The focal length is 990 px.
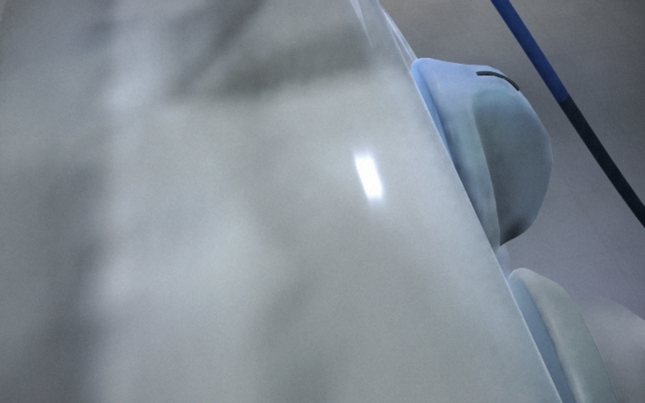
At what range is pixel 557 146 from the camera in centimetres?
174.7

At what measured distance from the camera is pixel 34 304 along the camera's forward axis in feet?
0.389

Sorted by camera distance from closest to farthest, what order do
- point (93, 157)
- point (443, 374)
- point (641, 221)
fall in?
point (443, 374), point (93, 157), point (641, 221)

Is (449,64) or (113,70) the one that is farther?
(449,64)

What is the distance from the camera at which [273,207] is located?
124 mm

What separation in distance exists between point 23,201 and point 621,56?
1.979 metres

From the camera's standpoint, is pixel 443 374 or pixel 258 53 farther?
pixel 258 53

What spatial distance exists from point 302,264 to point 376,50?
0.164ft

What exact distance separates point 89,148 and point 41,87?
2.3cm

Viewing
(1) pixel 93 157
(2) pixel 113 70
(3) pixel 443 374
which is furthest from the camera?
(2) pixel 113 70

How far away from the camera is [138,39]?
0.172 metres

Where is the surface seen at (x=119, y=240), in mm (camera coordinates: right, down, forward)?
(-26, 5, 127)

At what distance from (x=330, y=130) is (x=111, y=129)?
36mm

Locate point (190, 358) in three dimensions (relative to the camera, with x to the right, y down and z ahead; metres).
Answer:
(-0.015, 0.017, 0.109)

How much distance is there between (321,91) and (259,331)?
0.153 feet

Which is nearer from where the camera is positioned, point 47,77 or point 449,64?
point 47,77

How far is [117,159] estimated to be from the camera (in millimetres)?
142

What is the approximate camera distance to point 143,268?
122 millimetres

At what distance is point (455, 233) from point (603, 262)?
143.7 cm

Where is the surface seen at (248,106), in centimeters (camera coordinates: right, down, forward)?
(-1.1, -1.4, 14.4)

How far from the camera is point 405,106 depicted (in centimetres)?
13.9

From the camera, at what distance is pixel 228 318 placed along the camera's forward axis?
4.39 inches

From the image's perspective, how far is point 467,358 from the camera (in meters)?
0.099
